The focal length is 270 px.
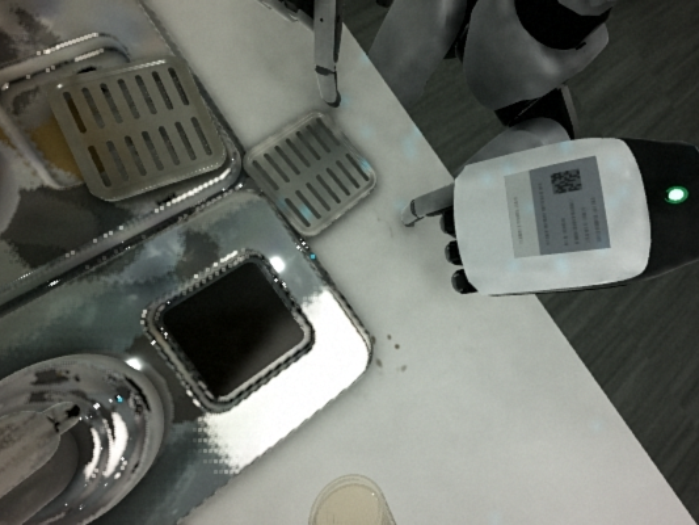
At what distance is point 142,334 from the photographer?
230 mm

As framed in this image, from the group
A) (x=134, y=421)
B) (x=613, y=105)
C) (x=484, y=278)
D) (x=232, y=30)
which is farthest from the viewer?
(x=613, y=105)

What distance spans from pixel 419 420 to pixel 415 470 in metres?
0.05

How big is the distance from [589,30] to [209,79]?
1.242 ft

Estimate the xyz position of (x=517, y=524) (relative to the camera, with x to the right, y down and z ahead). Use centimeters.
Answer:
(18.0, 27.7, 27.0)

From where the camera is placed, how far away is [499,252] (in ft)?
0.48

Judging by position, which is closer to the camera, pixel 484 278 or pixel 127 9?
pixel 484 278

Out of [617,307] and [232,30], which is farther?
[617,307]

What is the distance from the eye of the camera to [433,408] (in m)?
0.27

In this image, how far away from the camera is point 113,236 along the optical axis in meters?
0.24

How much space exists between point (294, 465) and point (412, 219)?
24.8 centimetres

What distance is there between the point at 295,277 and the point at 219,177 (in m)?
0.11

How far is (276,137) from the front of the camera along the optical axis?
0.27 m

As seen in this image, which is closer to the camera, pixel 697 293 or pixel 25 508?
pixel 25 508

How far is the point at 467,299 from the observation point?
0.29 m

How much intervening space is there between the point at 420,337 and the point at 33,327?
311 millimetres

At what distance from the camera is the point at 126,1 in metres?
0.25

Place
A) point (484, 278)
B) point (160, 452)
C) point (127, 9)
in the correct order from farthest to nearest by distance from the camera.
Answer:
point (127, 9) > point (160, 452) > point (484, 278)

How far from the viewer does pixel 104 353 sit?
22.6 cm

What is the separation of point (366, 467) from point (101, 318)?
260 mm

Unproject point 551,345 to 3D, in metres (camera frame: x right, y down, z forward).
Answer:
(0.236, 0.096, 0.292)

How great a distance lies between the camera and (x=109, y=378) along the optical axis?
206 millimetres

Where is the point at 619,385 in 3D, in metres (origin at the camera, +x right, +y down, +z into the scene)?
(1.183, 0.534, 1.069)
